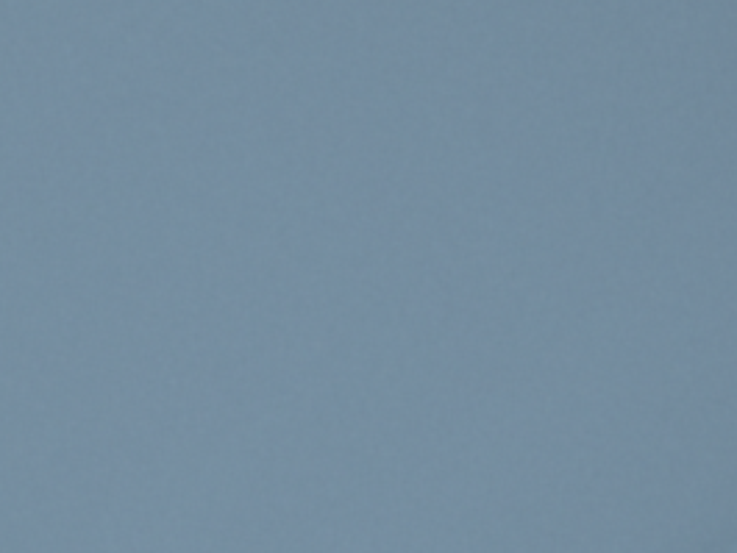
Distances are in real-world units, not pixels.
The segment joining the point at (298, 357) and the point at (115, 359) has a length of 1.3 cm.
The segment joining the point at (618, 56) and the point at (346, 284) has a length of 2.5 cm.
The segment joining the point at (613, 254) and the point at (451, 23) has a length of 2.0 cm.
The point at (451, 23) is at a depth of 60.0 cm.
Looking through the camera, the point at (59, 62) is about 59.9 cm away.
